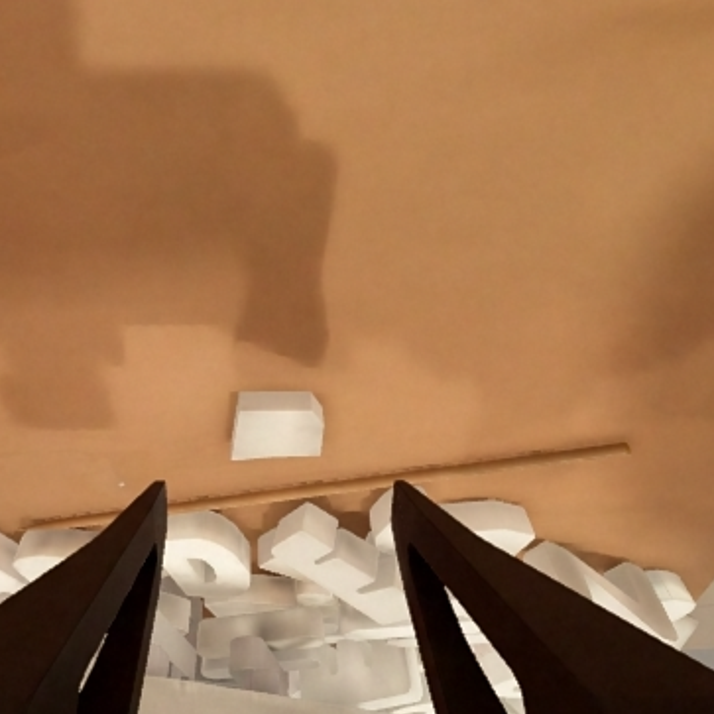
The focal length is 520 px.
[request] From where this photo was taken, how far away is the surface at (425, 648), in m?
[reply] 0.130 m.
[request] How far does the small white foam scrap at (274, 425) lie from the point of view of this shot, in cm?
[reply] 18.0 cm.
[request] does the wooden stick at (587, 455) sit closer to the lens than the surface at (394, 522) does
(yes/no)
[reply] No.
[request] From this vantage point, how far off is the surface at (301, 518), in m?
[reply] 0.223 m.
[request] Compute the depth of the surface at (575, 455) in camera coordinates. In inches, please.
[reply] 8.7 in.
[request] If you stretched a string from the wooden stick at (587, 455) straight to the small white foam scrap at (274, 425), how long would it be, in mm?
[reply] 117 mm.
